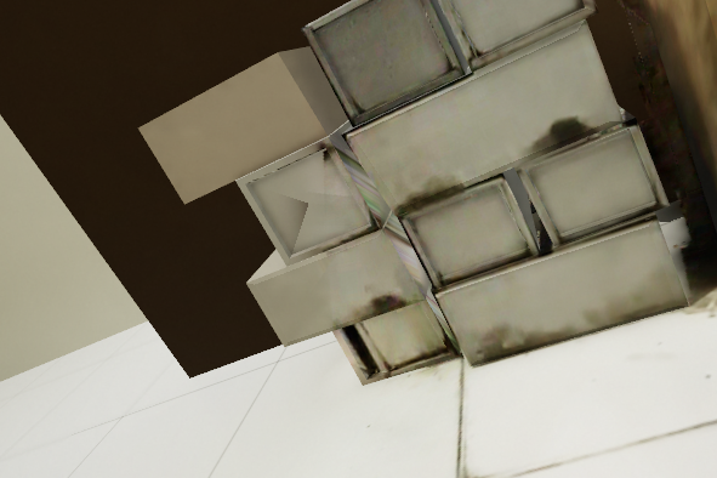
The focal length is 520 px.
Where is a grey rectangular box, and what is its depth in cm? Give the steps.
Position in the image: (561, 195)
Opposite edges: (536, 212), (650, 153)
Apparent size = √((650 - 536)² + (212 - 153)²) = 128 px
Actual size ≈ 10.5 cm
Distance from the camera = focal length · actual size / apparent size = 520 · 10.5 / 128 = 42.7 cm
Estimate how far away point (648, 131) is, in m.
0.631
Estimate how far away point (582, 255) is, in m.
0.467
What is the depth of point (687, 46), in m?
0.410
